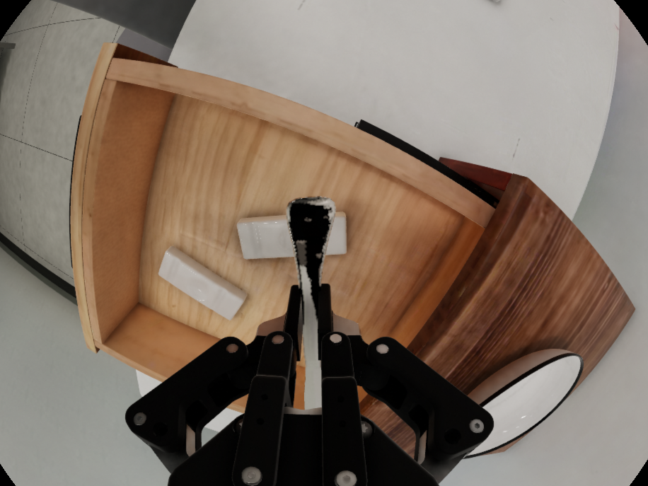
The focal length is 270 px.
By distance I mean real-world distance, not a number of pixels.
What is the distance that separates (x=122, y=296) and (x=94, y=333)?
0.055 meters

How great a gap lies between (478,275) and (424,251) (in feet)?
0.351

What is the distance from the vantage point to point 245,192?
0.769 feet

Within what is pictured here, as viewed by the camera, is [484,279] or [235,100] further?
[484,279]

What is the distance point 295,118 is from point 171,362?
0.266 meters

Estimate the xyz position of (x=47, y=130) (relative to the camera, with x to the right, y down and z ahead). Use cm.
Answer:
(-120.2, -50.9, 62.5)

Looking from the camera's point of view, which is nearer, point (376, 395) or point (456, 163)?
point (376, 395)

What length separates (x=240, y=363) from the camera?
0.308ft

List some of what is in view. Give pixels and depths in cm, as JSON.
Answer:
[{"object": "white block", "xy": [207, 283], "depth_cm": 25.1}]

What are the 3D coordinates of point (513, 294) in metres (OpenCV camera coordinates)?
(0.141, 0.037, 0.160)

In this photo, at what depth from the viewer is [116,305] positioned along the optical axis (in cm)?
22.2

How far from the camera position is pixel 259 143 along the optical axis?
0.218 m

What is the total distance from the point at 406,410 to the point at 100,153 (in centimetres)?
23.6

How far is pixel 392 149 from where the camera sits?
141 mm

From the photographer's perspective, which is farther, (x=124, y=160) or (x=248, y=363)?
(x=124, y=160)

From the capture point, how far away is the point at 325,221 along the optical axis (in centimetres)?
11.6

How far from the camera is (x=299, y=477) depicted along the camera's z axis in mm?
54

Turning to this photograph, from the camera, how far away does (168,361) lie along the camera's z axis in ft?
0.766
